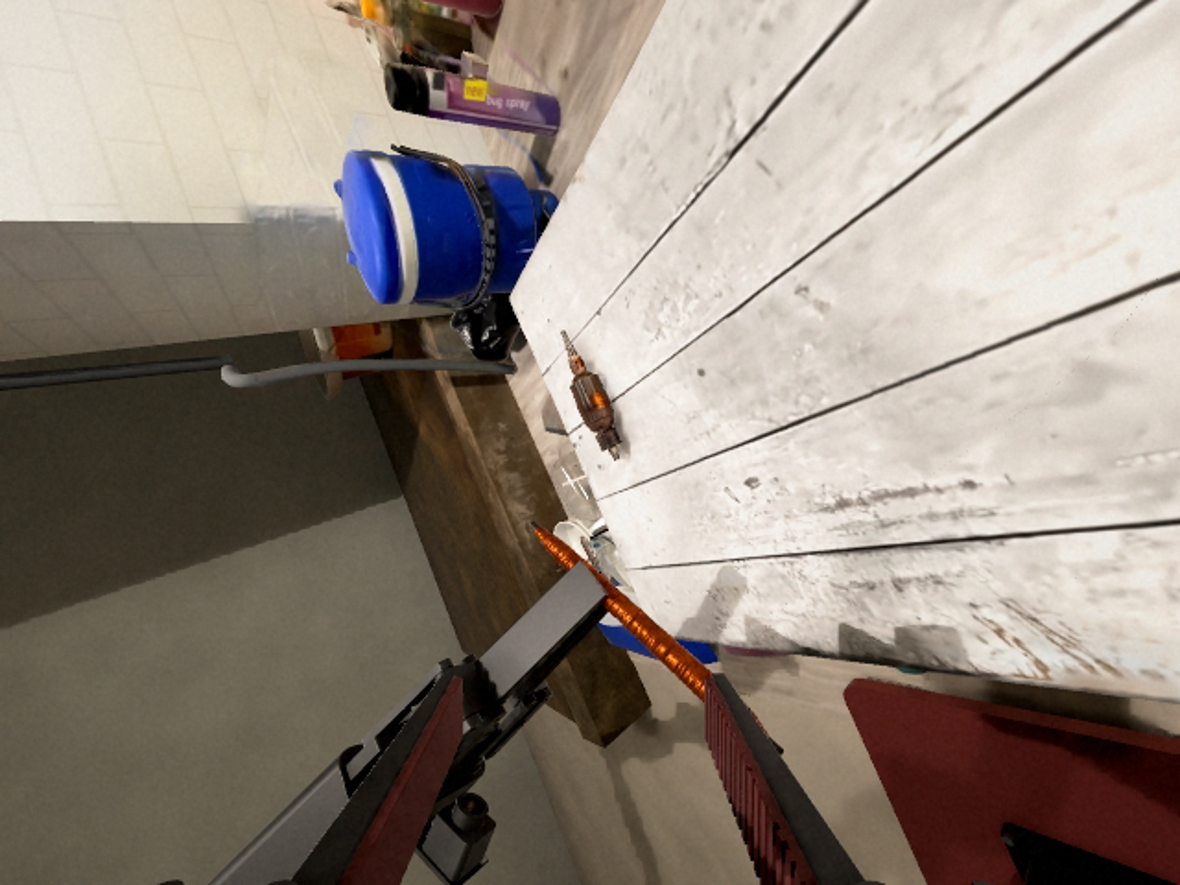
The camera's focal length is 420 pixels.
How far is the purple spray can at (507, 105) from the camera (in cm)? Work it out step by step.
Actual span ≈ 24.1 cm
Endpoints: (427, 92), (560, 114)
Span in pixels = √((560 − 427)² + (114 − 92)²) = 135 px
Depth = focal length × actual span ÷ span in pixels = 420 × 24.1 ÷ 135 = 75.0 cm
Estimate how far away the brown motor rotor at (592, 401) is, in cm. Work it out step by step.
Actual span ≈ 15.0 cm
Endpoints: (564, 330), (616, 460)
Span in pixels = √((616 − 564)² + (460 − 330)²) = 140 px
Depth = focal length × actual span ÷ span in pixels = 420 × 15.0 ÷ 140 = 45.0 cm
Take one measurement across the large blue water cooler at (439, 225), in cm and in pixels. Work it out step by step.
Actual span ≈ 28.2 cm
Endpoints: (424, 305), (452, 160)
Span in pixels = √((452 − 424)² + (305 − 160)²) = 148 px
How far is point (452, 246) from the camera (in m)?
0.720
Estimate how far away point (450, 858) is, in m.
0.196
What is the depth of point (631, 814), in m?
1.524
